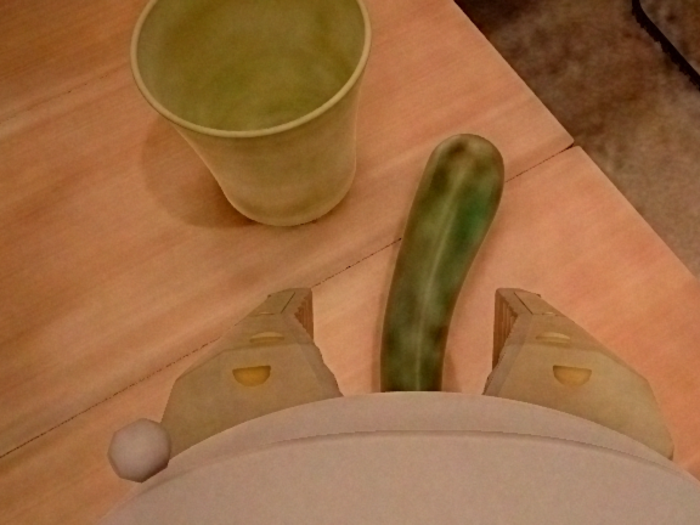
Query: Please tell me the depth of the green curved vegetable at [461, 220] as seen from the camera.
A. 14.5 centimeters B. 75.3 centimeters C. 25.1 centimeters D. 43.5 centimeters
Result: C. 25.1 centimeters
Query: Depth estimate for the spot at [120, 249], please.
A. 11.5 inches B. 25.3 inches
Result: A. 11.5 inches
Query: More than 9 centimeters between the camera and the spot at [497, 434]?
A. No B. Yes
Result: A. No
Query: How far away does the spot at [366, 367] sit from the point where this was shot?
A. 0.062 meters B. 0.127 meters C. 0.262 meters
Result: C. 0.262 meters
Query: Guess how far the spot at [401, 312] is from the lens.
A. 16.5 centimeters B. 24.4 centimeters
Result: B. 24.4 centimeters
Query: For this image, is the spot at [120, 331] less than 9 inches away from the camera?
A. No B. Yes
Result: A. No
